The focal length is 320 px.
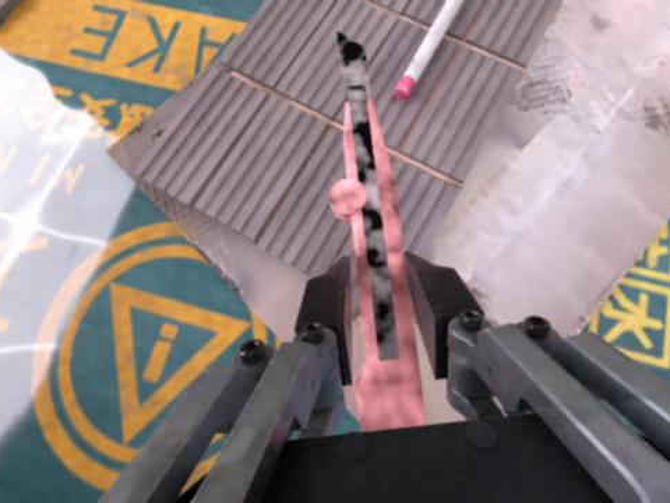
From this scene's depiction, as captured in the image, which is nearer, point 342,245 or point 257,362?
point 257,362

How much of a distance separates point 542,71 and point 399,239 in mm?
202

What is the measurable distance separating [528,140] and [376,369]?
0.641ft

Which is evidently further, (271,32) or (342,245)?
(271,32)

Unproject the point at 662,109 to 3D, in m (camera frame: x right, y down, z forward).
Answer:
(0.232, -0.101, 0.205)

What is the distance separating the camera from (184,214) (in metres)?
0.233

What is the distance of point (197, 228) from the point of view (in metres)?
0.229

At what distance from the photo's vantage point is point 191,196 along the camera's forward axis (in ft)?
0.722

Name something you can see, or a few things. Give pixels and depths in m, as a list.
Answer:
- white marker pen (452, 4): 0.215 m
- pink utility knife (387, 316): 0.123 m

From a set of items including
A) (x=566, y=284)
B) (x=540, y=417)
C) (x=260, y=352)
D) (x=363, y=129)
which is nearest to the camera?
(x=540, y=417)

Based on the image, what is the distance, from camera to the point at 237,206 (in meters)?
0.214

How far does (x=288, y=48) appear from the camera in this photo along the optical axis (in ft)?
0.779

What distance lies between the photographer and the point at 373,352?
0.122 meters

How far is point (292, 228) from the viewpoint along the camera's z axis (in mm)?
207

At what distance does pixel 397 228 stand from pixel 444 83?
5.73 inches

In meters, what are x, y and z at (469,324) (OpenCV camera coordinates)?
(0.030, 0.016, 0.068)

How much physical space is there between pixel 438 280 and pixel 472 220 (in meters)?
0.131

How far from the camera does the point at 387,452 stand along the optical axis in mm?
46
